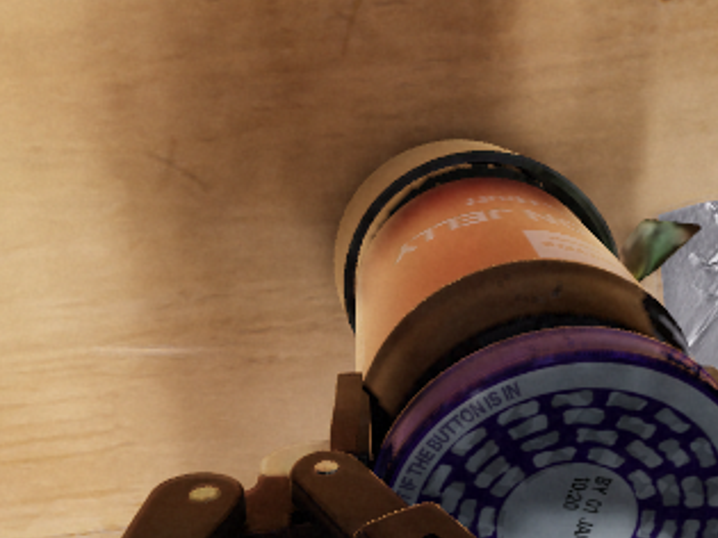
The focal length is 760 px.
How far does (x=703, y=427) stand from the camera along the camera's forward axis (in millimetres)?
115

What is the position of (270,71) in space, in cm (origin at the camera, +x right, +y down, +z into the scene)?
(-2.5, -5.5, 22.6)

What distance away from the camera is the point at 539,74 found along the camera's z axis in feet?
0.753

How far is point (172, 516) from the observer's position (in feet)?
0.343

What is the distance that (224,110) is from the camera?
0.229 metres

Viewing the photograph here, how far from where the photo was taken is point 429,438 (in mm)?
115

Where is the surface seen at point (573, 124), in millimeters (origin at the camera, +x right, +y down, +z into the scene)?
(66, -43, 234)

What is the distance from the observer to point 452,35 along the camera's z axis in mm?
225

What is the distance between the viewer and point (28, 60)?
0.223 metres

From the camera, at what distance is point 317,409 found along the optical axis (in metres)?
0.261

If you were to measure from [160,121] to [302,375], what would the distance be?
0.299ft

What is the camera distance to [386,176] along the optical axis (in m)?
0.222

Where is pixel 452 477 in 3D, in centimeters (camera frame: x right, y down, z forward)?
(1.5, 3.4, 11.9)
